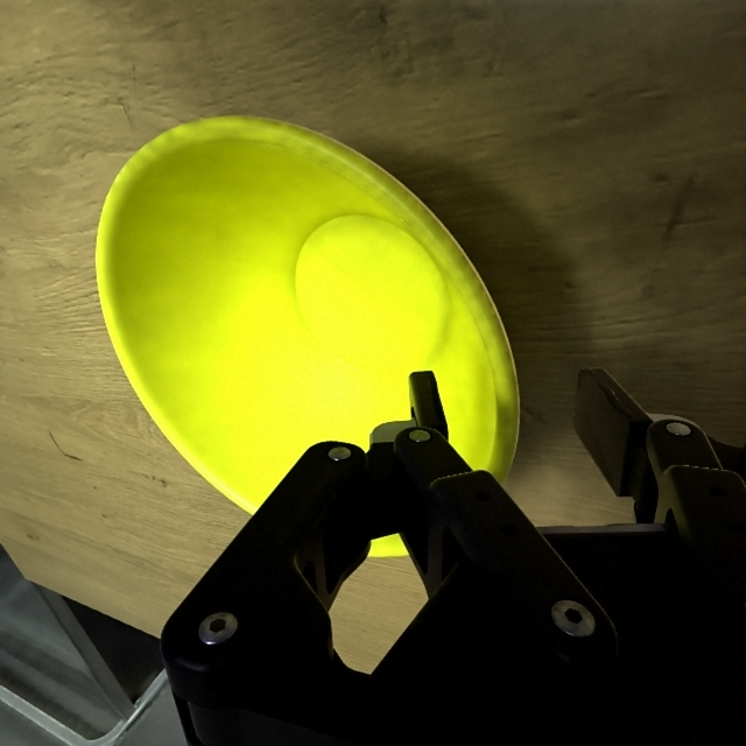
* **the spot at pixel [737, 408] offset from the jaw tips along pointing direction (cm):** 2.4
* **L/R of the spot at pixel [715, 211] w.r.t. gripper:** right
* **TCP lateral offset to the spot at pixel [99, 154] (cm):** 18.5 to the left
* **the spot at pixel [737, 408] lateral side vs the fingertips:** right
* **forward gap from the fingertips along the gripper's axis to the spot at pixel [715, 211] (cm):** 2.5
* **fingertip plane to the spot at pixel [99, 154] (cm):** 15.0
